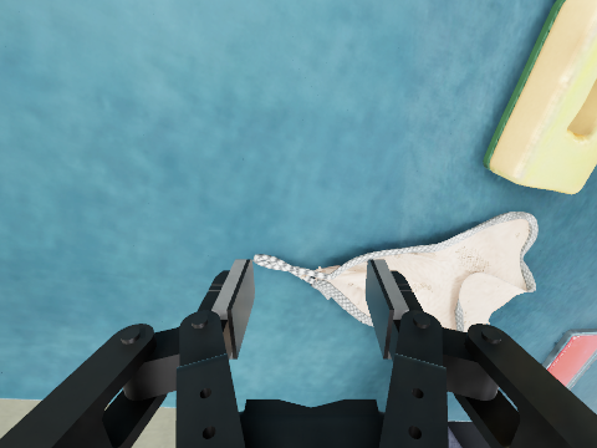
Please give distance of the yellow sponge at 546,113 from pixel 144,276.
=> 27.3 centimeters.
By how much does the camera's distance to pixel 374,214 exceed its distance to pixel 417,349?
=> 13.9 centimeters.
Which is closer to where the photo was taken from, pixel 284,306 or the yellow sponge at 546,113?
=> The yellow sponge at 546,113.
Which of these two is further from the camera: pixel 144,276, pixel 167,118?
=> Pixel 144,276.
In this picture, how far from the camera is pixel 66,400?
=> 7.2 centimeters.
